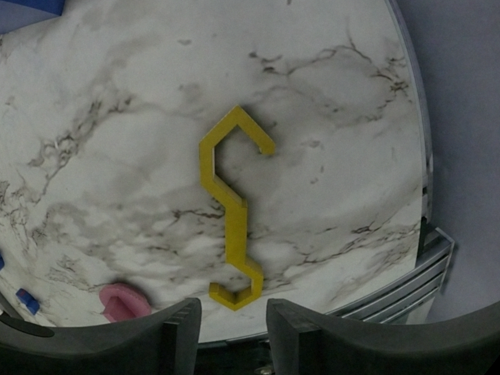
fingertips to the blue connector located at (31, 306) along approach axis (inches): 1
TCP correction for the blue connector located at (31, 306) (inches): left 9, down 5
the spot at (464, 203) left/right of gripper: right
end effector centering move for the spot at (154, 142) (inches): left 2, up 2
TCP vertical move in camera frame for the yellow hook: up
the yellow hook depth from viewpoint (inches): 4
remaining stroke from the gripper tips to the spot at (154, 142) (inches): 2
